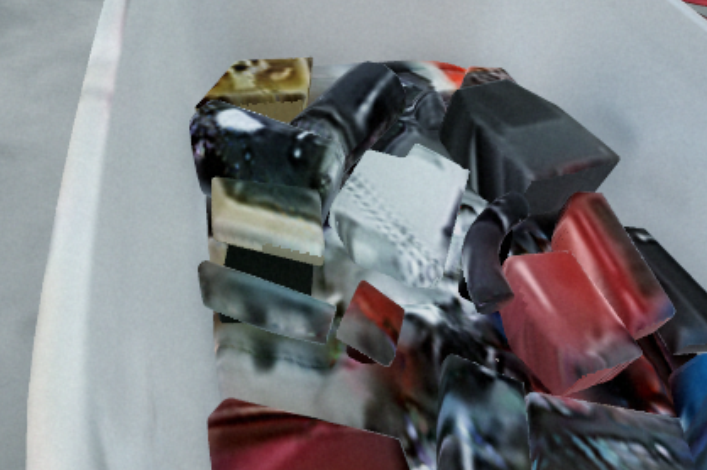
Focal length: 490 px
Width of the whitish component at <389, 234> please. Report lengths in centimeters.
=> Around 2.8 centimetres
